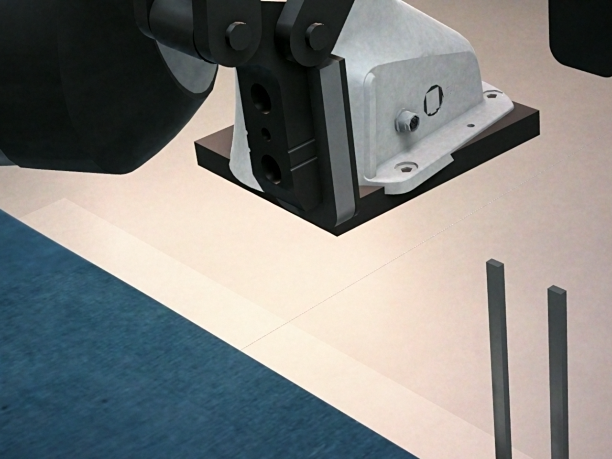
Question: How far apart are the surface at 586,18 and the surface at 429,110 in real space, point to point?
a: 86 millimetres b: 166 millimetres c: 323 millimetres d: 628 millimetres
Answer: d

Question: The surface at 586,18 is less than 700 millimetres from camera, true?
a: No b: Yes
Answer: b

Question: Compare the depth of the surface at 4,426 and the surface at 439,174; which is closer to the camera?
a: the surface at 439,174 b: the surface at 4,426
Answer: b

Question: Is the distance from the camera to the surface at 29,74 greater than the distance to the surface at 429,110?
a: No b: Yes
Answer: a

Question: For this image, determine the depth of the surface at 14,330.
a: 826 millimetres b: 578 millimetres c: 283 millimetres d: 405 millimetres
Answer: a

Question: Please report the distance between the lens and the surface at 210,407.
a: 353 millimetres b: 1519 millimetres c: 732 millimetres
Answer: c

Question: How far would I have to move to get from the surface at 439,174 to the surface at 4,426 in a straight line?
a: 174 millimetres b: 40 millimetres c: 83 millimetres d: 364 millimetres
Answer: d

